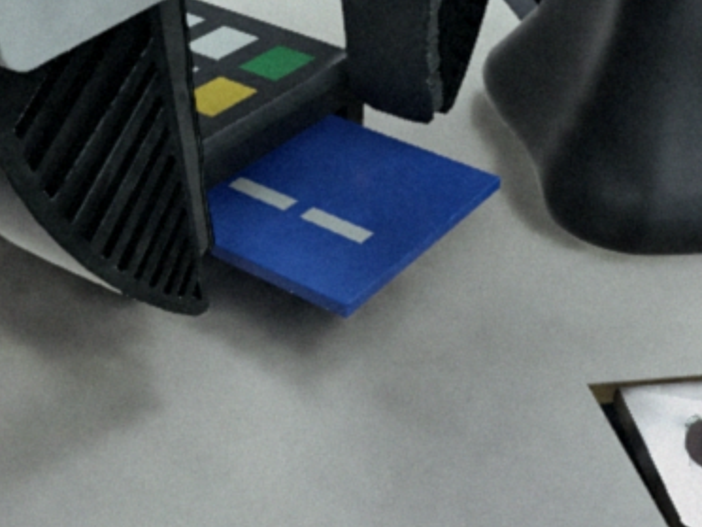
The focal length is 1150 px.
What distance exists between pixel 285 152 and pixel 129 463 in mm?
79

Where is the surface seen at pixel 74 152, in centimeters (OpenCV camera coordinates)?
(-3.8, -1.5, 15.8)

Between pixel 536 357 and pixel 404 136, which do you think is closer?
pixel 536 357

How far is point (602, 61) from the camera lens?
0.234 metres

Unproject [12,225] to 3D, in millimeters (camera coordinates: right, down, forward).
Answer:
(-49, -5, 164)

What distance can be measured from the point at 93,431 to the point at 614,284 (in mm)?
105

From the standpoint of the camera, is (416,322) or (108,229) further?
(416,322)

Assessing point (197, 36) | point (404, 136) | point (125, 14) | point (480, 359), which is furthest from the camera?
point (404, 136)

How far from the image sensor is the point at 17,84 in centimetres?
14.4

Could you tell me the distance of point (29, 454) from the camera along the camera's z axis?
0.608 feet

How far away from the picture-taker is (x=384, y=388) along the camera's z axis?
0.660 feet

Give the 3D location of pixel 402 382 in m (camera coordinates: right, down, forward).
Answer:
(0.009, 0.021, 0.202)

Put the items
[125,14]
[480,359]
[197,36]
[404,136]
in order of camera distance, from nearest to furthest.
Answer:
1. [125,14]
2. [480,359]
3. [197,36]
4. [404,136]

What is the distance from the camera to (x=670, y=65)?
22.5 cm

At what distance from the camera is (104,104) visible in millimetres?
160

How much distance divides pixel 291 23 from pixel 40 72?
0.607 ft

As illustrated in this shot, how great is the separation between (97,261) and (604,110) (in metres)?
0.114

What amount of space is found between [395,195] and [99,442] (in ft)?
0.247

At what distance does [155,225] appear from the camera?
0.573 ft

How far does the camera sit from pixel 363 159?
0.774ft

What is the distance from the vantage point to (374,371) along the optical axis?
0.671 ft

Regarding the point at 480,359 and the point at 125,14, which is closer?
the point at 125,14
